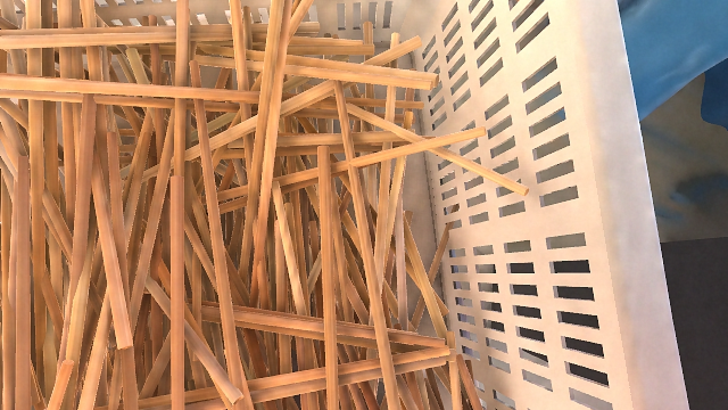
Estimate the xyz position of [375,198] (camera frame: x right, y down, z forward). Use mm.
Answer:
(9, -5, 307)

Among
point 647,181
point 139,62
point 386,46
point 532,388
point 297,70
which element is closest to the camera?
point 647,181

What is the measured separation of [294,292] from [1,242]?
18.1 cm

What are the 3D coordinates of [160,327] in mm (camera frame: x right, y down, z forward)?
(-123, 74, 256)

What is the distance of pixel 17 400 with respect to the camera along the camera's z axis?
8.59 inches

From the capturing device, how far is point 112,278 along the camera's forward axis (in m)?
0.223

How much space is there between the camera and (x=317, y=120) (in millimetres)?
300

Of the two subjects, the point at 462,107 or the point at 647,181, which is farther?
the point at 462,107

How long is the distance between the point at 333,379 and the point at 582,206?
5.93 inches

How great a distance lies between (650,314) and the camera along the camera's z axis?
0.165 metres

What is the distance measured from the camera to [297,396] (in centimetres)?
27.0

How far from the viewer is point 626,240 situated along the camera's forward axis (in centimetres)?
16.8

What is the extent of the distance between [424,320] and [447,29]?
0.721 feet

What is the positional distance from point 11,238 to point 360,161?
213 millimetres

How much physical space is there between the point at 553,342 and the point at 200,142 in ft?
0.714

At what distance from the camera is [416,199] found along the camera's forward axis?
0.349 meters

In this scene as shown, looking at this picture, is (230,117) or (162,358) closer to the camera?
(162,358)

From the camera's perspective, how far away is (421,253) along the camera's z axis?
34.4 centimetres

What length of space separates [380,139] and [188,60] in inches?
5.20

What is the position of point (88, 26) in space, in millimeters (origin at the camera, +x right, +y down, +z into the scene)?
(-164, -106, 251)

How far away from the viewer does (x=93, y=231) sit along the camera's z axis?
24.0cm

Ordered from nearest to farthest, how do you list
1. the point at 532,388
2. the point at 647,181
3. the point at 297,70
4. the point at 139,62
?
the point at 647,181 < the point at 532,388 < the point at 297,70 < the point at 139,62

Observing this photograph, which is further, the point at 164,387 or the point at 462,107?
the point at 462,107
